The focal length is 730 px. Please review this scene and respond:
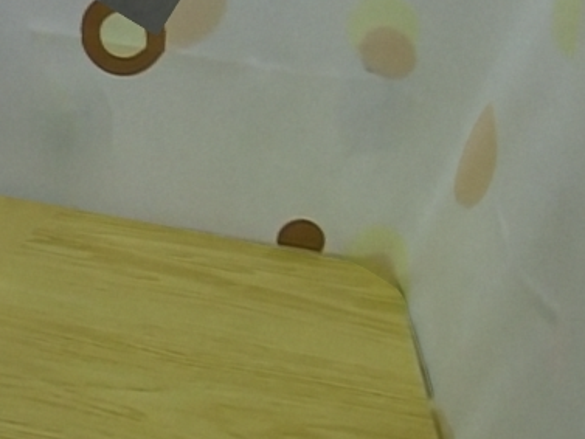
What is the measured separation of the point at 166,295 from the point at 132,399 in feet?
0.396

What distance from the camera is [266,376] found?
53.0 centimetres

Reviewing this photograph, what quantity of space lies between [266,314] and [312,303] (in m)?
0.046

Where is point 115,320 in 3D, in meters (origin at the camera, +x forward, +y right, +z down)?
(0.546, -0.133, 0.076)

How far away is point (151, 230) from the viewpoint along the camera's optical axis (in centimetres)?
67.0

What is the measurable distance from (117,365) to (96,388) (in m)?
0.027

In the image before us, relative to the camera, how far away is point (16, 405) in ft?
1.485

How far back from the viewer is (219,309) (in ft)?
1.922

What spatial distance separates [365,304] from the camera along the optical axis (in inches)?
24.98

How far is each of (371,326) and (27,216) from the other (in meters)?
0.318

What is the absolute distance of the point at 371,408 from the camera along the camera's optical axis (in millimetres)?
525

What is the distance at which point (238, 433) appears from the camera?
0.477 meters

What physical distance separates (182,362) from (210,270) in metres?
0.123

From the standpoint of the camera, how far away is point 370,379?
552mm

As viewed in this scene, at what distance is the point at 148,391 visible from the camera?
49.0cm

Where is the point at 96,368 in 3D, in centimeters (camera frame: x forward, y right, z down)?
(49.8, -13.4, 10.2)

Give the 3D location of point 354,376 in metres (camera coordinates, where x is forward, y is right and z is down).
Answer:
(0.551, 0.042, 0.111)
